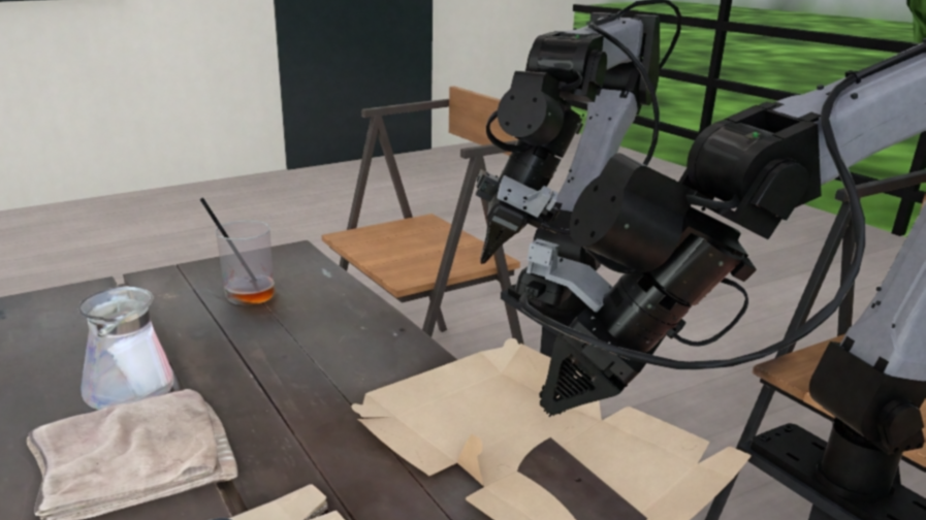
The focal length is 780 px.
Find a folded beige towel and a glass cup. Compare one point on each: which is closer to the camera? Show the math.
Folded beige towel: pixel (94, 465), depth ≈ 83.9 cm
Glass cup: pixel (241, 249), depth ≈ 117.1 cm
Comparison: 83.9 < 117.1
Answer: folded beige towel
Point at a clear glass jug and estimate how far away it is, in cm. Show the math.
Position in the image: (145, 368)
Edges: (106, 289), (131, 402)
Size in the image = √((131 - 106)² + (402 - 289)²) = 116 px
Actual size ≈ 14.7 cm
Depth = focal length × actual size / size in the image = 780 × 14.7 / 116 = 98.8 cm
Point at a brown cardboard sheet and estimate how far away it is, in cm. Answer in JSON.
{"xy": [637, 461], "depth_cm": 85.3}
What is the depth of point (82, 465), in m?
0.834
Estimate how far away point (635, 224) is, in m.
0.551
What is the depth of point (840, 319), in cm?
162.8
